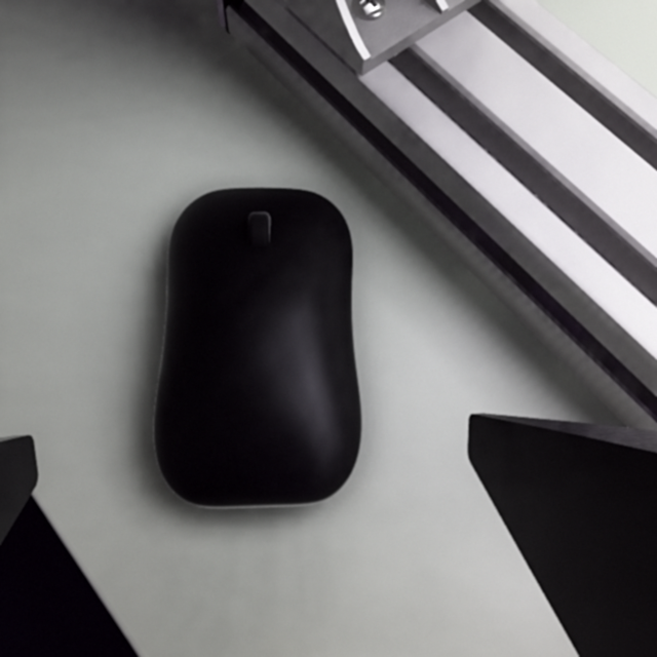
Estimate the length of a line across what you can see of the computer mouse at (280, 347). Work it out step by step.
True size ≈ 5.9 cm
Edges: (162, 347), (354, 347)
Size in pixels = 354 − 162 = 192 px
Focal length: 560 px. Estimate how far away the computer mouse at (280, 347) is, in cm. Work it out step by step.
Depth = focal length × true size ÷ size in pixels = 560 × 5.9 ÷ 192 = 17.2 cm
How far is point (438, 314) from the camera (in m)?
0.209
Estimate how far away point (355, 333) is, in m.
0.205
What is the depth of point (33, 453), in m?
0.110
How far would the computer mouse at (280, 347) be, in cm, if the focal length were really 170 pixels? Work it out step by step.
Depth = focal length × true size ÷ size in pixels = 170 × 5.9 ÷ 192 = 5.2 cm
